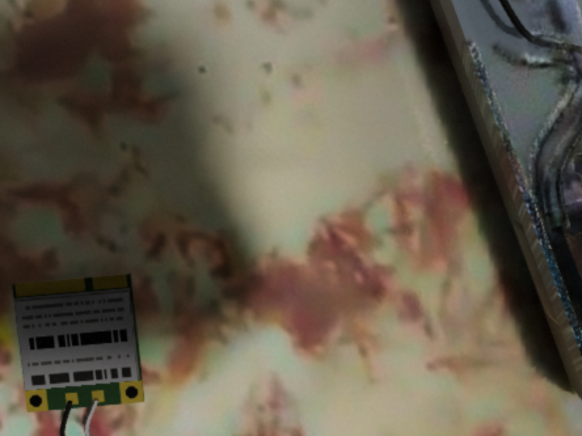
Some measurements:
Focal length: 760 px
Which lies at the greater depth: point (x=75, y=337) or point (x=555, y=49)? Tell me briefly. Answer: Depth comparison of point (x=75, y=337) and point (x=555, y=49): the farther is point (x=75, y=337).
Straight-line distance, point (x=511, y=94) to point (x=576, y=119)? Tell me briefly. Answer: Measured in 3D, the distance from point (x=511, y=94) to point (x=576, y=119) is 14 millimetres.
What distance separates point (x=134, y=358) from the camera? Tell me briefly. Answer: The distance between the lens and point (x=134, y=358) is 177 millimetres.
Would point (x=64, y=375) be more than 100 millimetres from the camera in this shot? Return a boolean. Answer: true
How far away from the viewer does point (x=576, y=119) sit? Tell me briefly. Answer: Relative to the camera, point (x=576, y=119) sits at a depth of 150 millimetres.
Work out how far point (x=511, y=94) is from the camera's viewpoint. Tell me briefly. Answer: Point (x=511, y=94) has a depth from the camera of 149 millimetres.
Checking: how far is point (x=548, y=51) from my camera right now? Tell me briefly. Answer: From where the picture was taken, point (x=548, y=51) is about 148 millimetres away.
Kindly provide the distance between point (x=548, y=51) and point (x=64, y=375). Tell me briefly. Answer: The distance separating point (x=548, y=51) and point (x=64, y=375) is roughly 126 millimetres.
